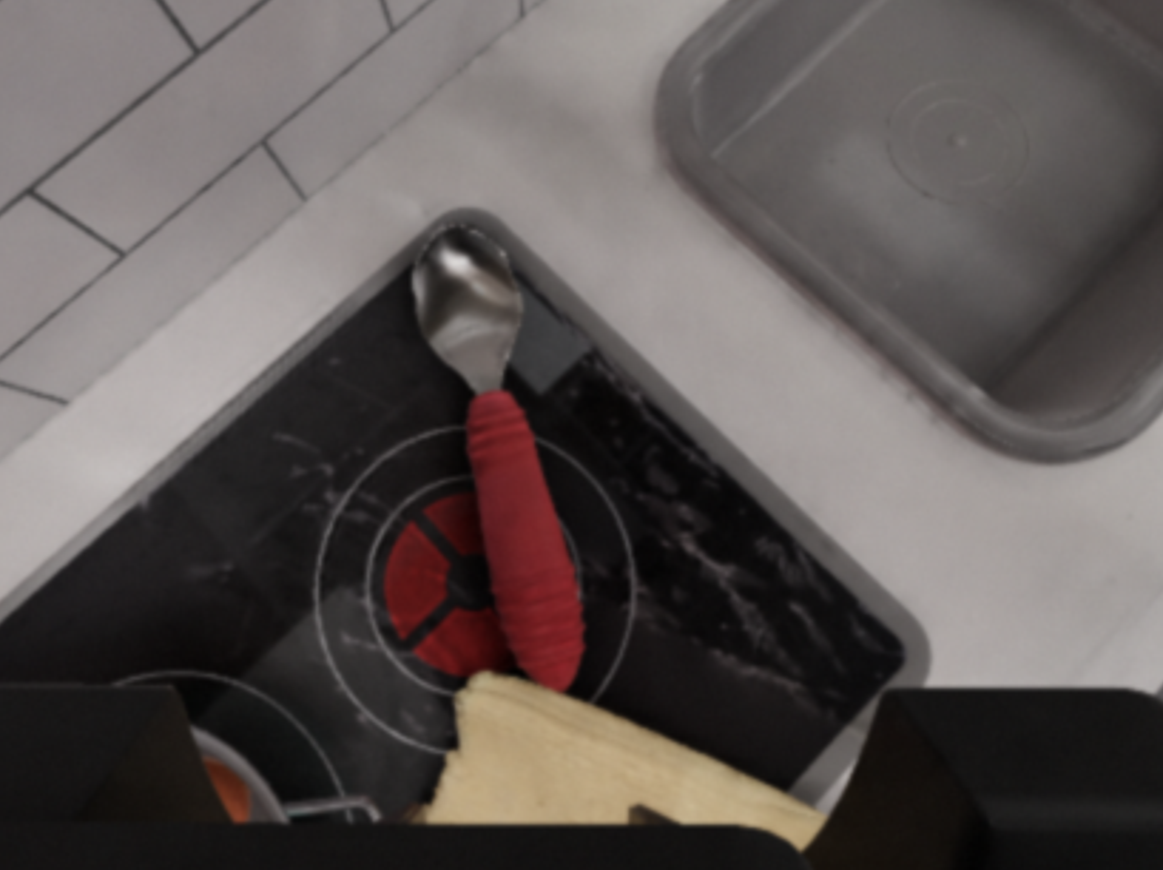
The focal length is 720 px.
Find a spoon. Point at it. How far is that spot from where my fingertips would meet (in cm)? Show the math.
Where the fingertips would meet: pixel (526, 823), depth ≈ 14.3 cm
Spoon: pixel (487, 305), depth ≈ 22.3 cm
Ahead = object depth - fingertip depth = 22.3 - 14.3 = 8.0 cm
Right of the fingertips ≈ -1.2 cm
Down from the fingertips ≈ -11.1 cm
Distance = √(ahead² + right² + down²) = √(8.0² + (-1.2)² + (-11.1)²) = 13.7 cm
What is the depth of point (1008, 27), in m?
0.314
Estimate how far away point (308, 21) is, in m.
0.185
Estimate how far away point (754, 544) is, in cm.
20.5
